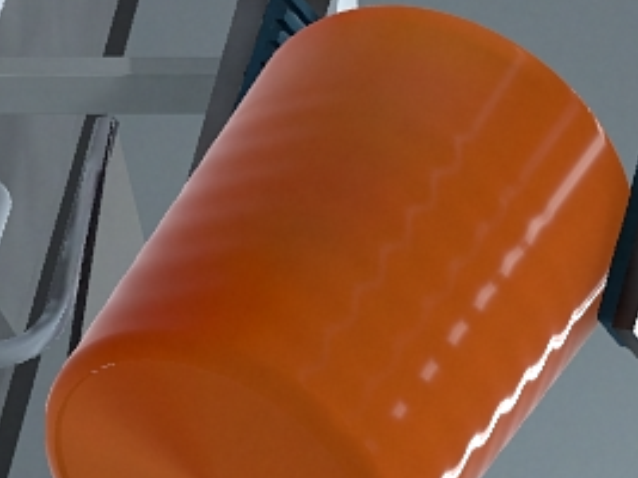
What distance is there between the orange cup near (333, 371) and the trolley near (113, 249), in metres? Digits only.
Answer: 1.415
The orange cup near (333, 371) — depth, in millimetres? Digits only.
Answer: 270
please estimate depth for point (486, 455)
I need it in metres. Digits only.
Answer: 0.296
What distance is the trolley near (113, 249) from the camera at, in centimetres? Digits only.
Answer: 167.6
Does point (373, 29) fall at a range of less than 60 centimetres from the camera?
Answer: Yes.
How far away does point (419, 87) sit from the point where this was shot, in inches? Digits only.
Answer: 12.0
